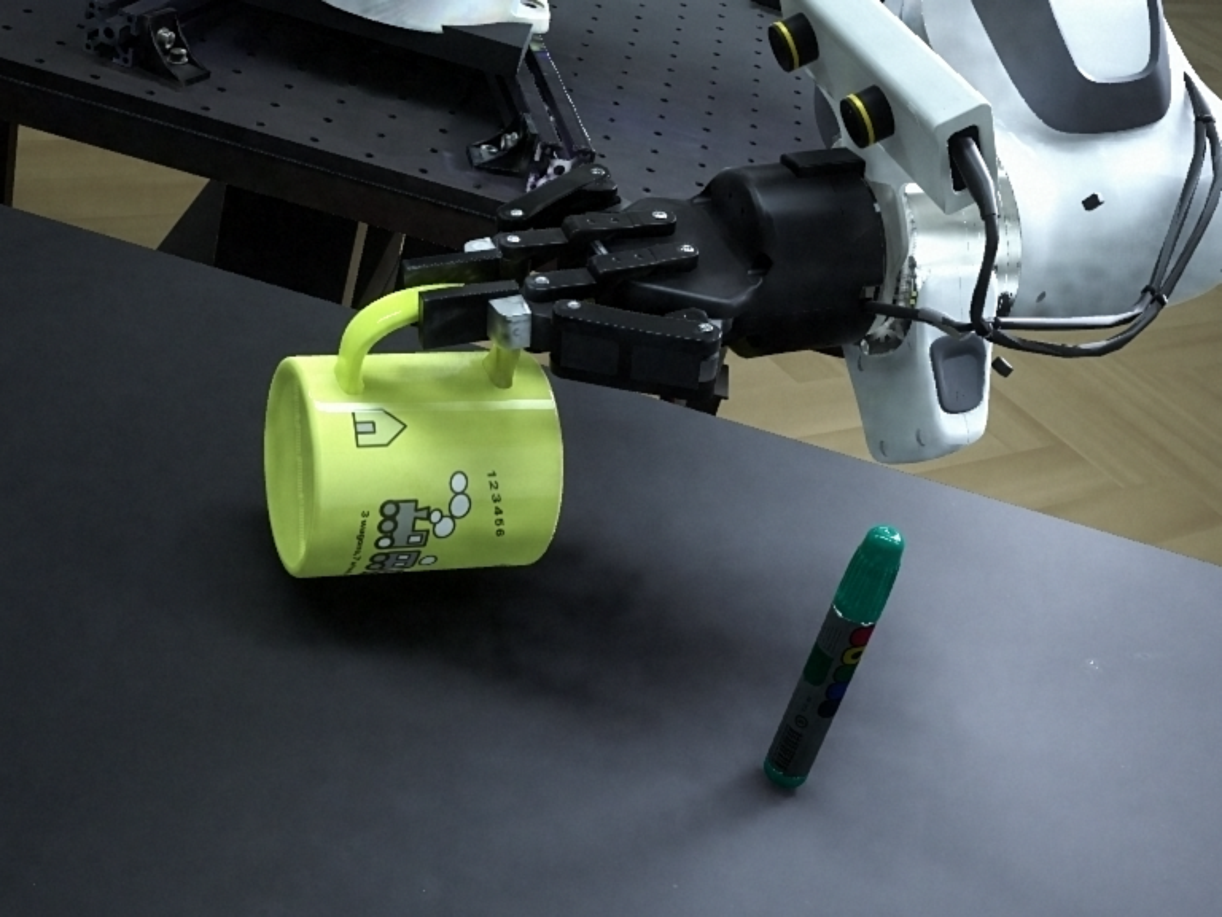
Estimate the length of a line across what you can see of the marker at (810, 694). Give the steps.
Actual span ≈ 1.7 cm
Endpoints: (795, 688), (838, 707)
Span in the image = sqrt((838 - 795)^2 + (707 - 688)^2) = 47 px
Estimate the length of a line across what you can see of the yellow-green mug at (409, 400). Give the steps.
Actual span ≈ 10.8 cm
Endpoints: (403, 290), (420, 569)
Span in the image = sqrt((420 - 403)^2 + (569 - 290)^2) = 280 px
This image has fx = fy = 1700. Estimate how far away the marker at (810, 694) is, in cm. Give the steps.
Distance = focal length * actual span / span in the image = 1700 * 1.7 / 47 = 61.5 cm
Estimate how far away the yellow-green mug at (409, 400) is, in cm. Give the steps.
Distance = focal length * actual span / span in the image = 1700 * 10.8 / 280 = 65.6 cm
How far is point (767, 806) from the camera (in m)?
0.631
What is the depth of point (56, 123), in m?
0.907
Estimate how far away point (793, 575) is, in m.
0.760
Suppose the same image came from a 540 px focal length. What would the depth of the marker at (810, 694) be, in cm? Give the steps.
Distance = focal length * actual span / span in the image = 540 * 1.7 / 47 = 19.5 cm
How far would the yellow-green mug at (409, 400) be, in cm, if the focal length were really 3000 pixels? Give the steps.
Distance = focal length * actual span / span in the image = 3000 * 10.8 / 280 = 115.7 cm
